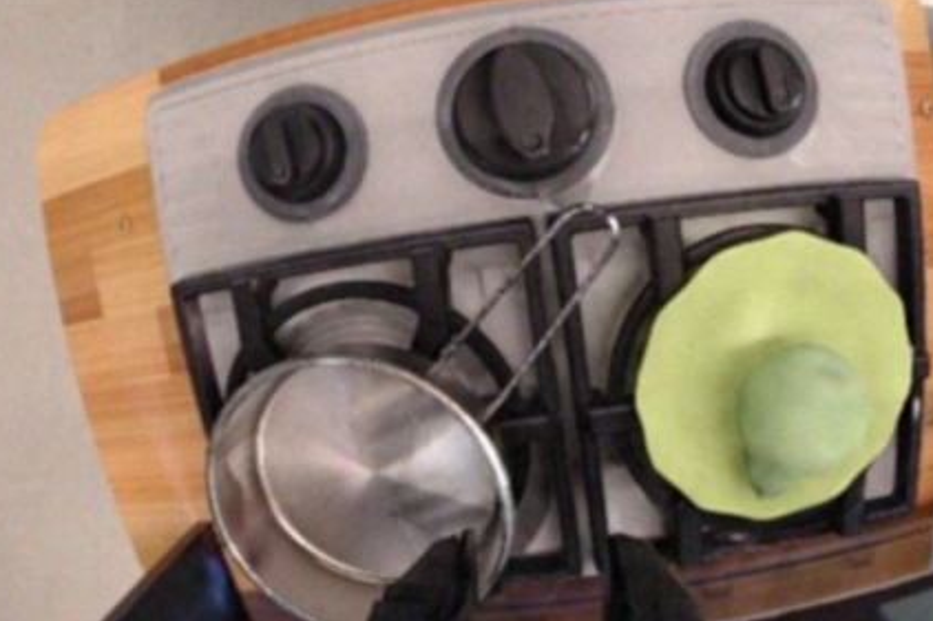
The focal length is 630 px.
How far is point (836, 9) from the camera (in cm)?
18.6
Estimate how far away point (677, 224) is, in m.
0.187
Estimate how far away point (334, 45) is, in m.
0.193
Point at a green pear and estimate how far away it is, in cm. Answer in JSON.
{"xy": [799, 403], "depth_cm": 15.9}
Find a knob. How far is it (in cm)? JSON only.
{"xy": [547, 104], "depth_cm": 17.6}
